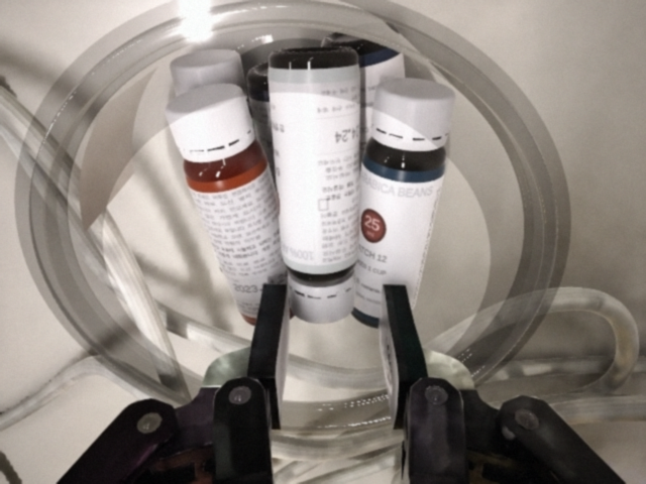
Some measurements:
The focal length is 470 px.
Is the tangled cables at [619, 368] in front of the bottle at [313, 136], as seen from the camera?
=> no
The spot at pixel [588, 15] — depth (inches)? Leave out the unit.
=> 5.9
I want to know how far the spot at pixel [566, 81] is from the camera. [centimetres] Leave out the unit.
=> 16.1
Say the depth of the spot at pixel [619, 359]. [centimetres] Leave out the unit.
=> 21.3
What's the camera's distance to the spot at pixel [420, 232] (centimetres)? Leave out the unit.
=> 13.7
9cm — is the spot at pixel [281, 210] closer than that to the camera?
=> no
